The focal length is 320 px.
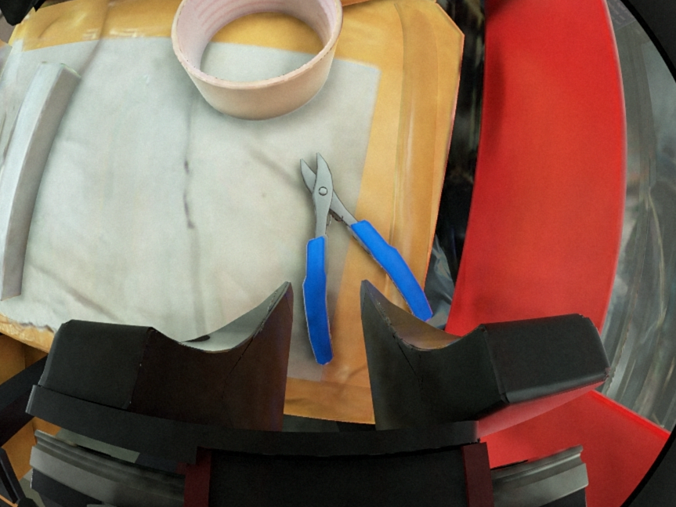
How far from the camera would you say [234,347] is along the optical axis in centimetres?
6.7

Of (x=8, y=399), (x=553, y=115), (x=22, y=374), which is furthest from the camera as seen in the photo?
(x=22, y=374)

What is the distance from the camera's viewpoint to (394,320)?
9.1 cm

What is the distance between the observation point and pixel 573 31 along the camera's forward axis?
4.20 inches

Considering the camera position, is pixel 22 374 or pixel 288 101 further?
pixel 22 374

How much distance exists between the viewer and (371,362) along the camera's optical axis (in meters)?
0.118

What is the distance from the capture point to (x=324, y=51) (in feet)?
0.418

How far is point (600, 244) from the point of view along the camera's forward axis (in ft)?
0.323

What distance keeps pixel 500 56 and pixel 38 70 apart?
0.332 m

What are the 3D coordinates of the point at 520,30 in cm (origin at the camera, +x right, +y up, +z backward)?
(12.6, 15.5, -15.4)

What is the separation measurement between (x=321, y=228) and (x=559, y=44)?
180mm

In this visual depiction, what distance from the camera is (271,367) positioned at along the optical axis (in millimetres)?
100

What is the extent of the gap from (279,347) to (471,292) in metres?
0.135

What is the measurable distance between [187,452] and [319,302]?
15.3 centimetres

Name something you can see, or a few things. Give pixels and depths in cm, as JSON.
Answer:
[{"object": "blue handled pliers", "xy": [406, 279], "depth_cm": 18.4}, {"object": "light grey block", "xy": [52, 77], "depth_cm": 12.3}]

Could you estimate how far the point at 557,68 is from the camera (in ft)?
0.408

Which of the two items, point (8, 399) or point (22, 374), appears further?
point (22, 374)

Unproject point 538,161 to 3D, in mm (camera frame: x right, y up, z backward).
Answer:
(109, 51, -143)
